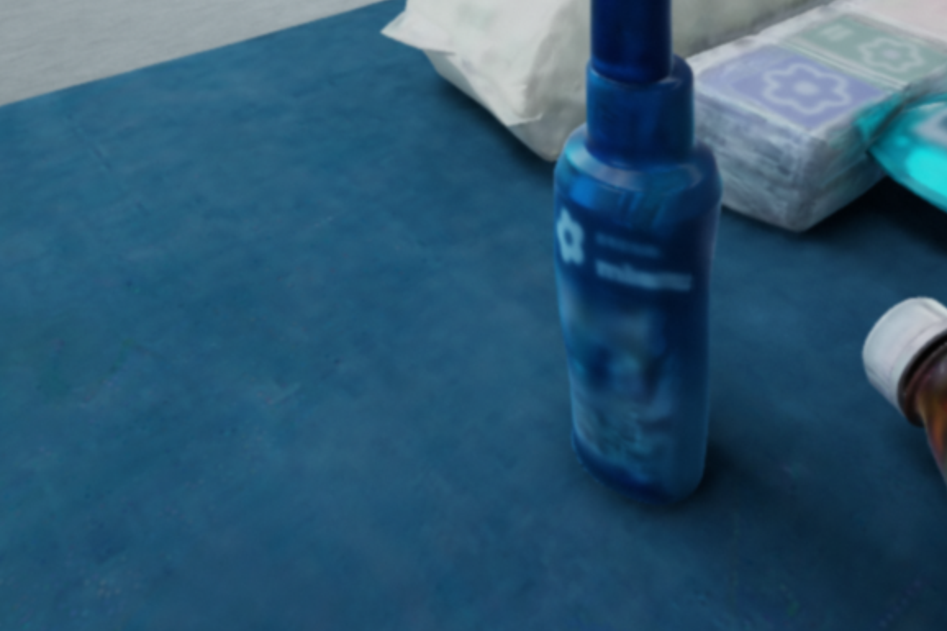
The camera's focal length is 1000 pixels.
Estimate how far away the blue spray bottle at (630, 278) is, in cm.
24.4
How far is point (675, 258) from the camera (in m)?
0.229
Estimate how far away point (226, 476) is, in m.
0.287
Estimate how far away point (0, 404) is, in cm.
31.5
